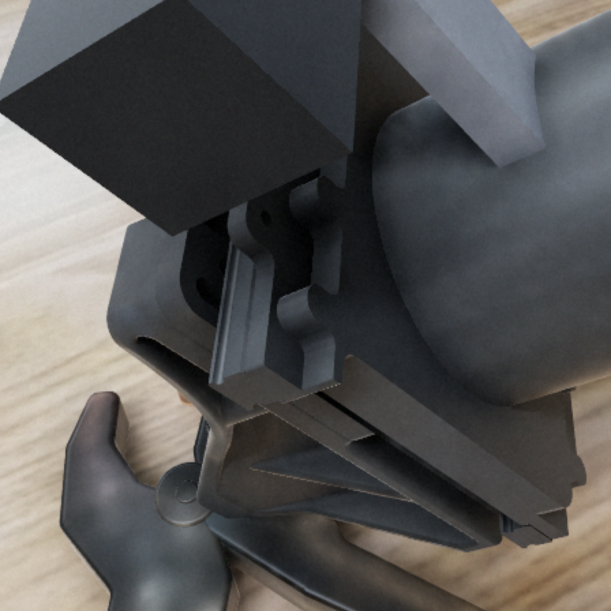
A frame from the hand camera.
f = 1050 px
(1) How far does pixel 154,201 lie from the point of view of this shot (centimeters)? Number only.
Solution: 11.3
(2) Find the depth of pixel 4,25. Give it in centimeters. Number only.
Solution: 40.7
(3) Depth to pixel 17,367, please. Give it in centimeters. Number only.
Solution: 32.2
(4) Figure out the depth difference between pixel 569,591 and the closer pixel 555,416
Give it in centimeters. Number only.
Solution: 7.4
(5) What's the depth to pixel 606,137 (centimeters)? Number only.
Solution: 14.6
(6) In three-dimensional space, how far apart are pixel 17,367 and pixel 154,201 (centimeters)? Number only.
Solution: 22.2
